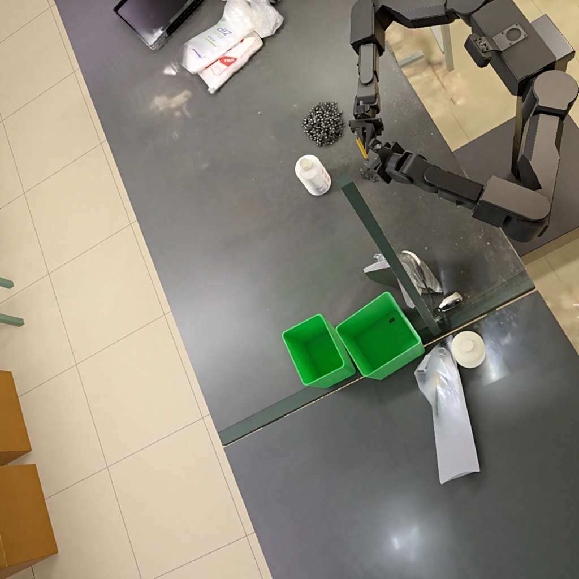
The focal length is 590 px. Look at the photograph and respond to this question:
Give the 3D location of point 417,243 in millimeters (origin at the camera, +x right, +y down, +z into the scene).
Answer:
(442, -157, 2044)

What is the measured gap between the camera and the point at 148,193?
2.458m

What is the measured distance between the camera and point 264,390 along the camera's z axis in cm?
210.6

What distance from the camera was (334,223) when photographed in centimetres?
216.1

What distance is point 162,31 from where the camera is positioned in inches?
101.69

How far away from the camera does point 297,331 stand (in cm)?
195.5

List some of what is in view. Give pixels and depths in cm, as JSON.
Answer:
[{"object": "green crate", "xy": [365, 331], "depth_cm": 203.1}, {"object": "crumpled clear plastic bag", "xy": [269, 21], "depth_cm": 238.9}]

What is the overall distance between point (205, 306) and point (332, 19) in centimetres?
124.4

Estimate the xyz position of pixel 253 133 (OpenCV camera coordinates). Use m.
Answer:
(-0.143, -0.620, 2.357)

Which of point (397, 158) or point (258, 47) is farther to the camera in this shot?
point (258, 47)

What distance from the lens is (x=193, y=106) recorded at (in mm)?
2482

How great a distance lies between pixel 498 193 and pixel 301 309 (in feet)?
2.841

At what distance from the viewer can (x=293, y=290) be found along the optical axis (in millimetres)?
2154

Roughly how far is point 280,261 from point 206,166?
0.533 meters

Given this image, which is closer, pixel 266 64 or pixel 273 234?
pixel 273 234

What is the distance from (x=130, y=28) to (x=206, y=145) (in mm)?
764

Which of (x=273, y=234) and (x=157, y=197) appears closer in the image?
(x=273, y=234)

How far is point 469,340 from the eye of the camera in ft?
5.676
